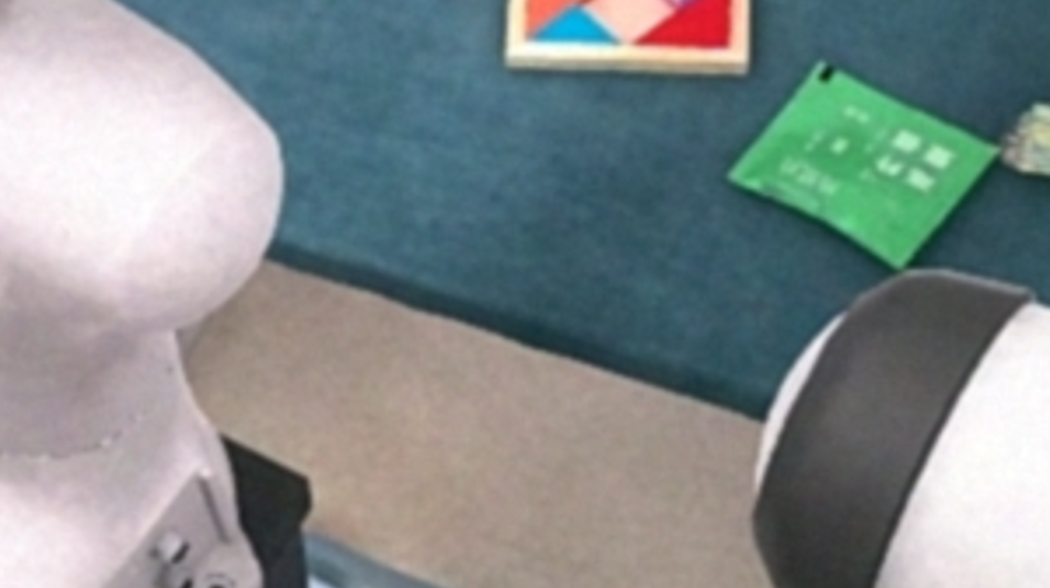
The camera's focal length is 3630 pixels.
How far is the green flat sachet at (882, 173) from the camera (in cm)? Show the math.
Actual size ≈ 9.5 cm
Edge pixels: (777, 119), (951, 209)
Size in pixels = √((951 - 777)² + (209 - 119)²) = 196 px
Depth = focal length · actual size / size in pixels = 3630 · 9.5 / 196 = 175.9 cm
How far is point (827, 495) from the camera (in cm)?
89.7
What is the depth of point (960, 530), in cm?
87.9
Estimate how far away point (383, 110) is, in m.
1.808
